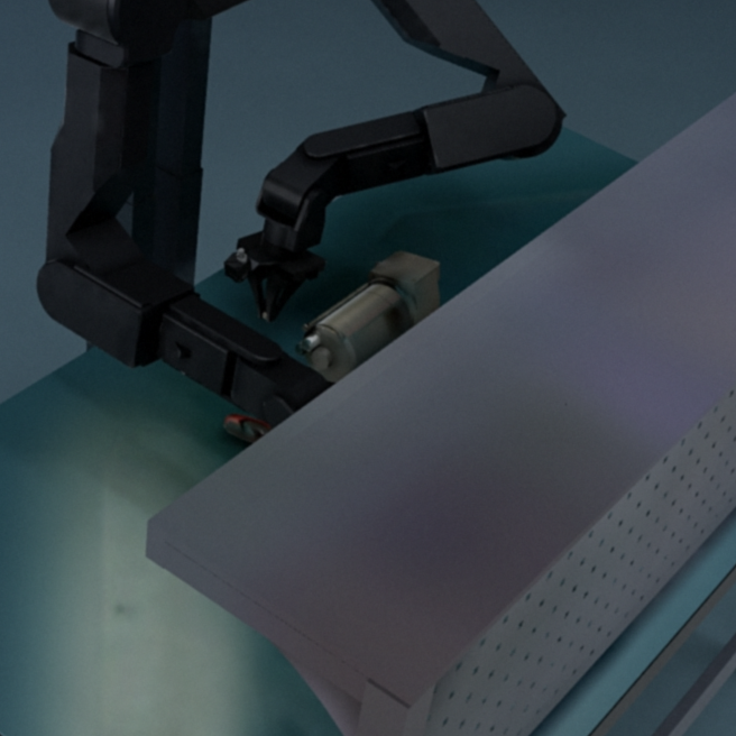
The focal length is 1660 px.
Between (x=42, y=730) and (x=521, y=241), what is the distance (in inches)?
44.38

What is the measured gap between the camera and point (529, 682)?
164.5 cm

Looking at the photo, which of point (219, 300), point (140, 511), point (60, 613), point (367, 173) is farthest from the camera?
point (219, 300)

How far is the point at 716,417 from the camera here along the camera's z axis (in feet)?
5.796

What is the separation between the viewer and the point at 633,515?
1.672m

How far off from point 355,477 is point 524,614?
0.754 ft

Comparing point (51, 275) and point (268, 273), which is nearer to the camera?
point (51, 275)

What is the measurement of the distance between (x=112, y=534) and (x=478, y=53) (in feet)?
2.475

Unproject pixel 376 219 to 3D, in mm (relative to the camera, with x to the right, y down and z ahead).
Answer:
(13, -222, 2476)

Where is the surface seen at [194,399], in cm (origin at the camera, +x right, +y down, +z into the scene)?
(-22.0, 4.1, 210.1)

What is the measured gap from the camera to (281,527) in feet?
4.422

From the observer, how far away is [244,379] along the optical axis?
1.868 metres

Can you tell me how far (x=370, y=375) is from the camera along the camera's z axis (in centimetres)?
151.7

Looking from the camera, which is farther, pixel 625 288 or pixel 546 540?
pixel 625 288

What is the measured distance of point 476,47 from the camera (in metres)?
2.091

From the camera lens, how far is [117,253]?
197.7 centimetres

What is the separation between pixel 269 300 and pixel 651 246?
57.6 centimetres
